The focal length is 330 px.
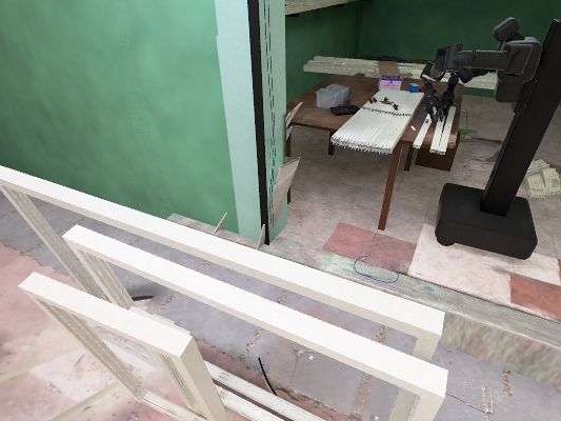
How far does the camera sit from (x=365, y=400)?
1.826 metres

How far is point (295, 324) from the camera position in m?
0.854

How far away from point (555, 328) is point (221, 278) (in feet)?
6.961

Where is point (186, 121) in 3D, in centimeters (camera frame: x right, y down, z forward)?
(-60.7, -57.4, 217.2)

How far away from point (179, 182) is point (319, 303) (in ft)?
4.488

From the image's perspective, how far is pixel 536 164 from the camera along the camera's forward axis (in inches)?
127.54

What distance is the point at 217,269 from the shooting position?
266.0cm

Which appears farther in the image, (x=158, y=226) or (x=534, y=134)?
(x=534, y=134)

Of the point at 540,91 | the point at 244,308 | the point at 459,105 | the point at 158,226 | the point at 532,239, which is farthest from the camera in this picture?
the point at 459,105

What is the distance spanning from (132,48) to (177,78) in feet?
1.155

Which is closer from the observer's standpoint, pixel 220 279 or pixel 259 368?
pixel 259 368

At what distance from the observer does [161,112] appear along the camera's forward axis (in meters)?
2.233

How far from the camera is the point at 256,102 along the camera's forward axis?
1.839 meters

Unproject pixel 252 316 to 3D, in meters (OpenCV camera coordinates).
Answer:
(-0.075, 0.280, 0.882)

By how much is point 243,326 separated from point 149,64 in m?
1.767

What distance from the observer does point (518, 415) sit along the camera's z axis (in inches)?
68.75

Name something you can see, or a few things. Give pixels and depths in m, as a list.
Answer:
- beige board (279, 188): 2.280 m
- cream window frames (380, 364): 0.764 m
- long white metal profile (396, 138): 1.936 m

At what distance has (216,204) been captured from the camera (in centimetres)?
247.1
